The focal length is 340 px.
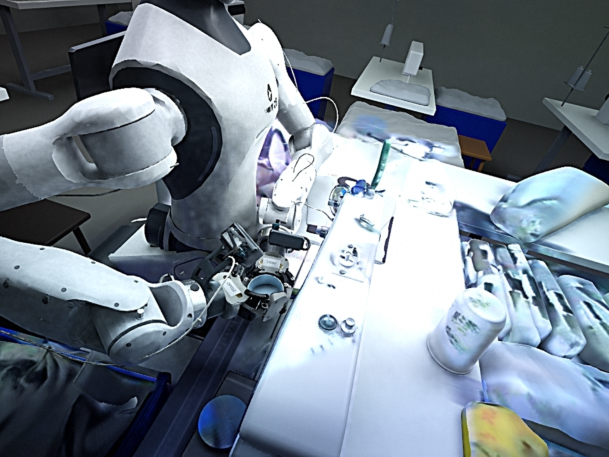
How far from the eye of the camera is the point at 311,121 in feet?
3.15

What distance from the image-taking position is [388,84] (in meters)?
2.17

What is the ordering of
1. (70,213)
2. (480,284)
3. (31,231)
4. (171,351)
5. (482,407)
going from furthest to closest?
(70,213) > (31,231) > (171,351) > (480,284) > (482,407)

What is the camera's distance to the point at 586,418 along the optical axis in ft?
1.97

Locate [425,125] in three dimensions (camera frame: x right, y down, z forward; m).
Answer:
(0.630, -0.534, 1.748)

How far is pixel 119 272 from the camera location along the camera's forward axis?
0.44 metres

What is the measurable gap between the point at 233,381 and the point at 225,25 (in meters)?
0.61

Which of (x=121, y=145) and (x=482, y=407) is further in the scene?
(x=482, y=407)

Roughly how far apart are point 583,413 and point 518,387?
113mm

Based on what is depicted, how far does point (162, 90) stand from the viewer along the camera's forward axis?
536mm

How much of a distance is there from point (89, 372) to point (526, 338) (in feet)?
3.04

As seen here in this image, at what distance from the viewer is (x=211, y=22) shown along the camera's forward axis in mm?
564

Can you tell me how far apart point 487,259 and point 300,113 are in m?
0.65

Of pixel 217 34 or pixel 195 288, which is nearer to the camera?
pixel 195 288

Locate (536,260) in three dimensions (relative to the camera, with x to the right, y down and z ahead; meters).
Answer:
(0.630, 0.088, 0.913)

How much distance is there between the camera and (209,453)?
48.0cm

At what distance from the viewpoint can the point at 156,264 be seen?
948mm

